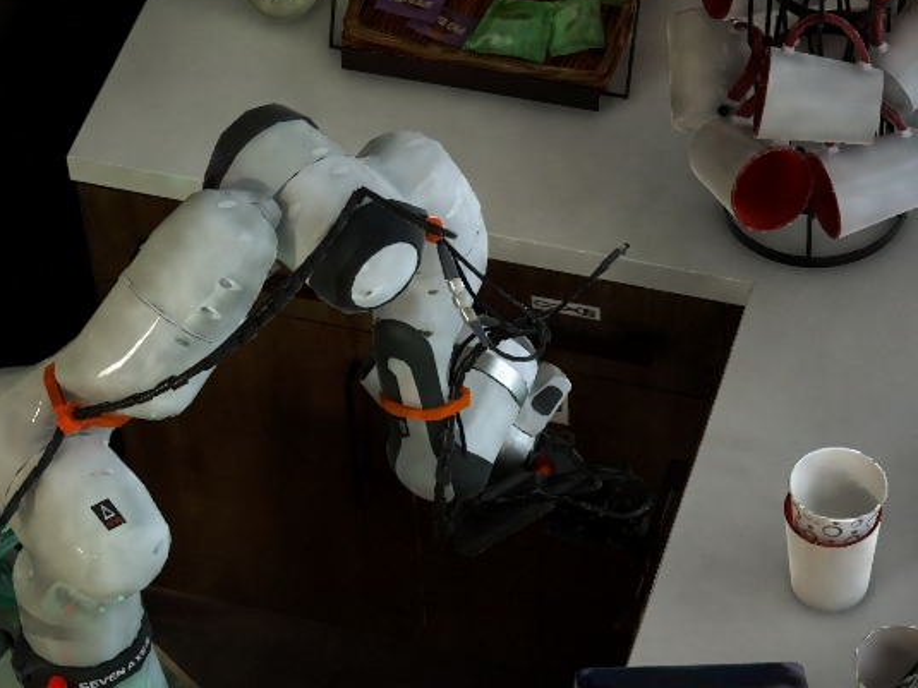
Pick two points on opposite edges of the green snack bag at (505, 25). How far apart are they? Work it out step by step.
Physical size: about 7.5 cm
Endpoints: (480, 21), (549, 33)
Apparent size = sqrt((549 - 480)^2 + (33 - 21)^2) = 70 px
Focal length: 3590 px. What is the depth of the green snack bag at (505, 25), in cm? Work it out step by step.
Depth = focal length * physical size / apparent size = 3590 * 7.5 / 70 = 384.6 cm
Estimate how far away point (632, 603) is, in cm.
350.6
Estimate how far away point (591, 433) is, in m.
3.88
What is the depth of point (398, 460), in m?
3.35
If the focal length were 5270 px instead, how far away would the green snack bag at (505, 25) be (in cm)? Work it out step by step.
Depth = focal length * physical size / apparent size = 5270 * 7.5 / 70 = 564.6 cm
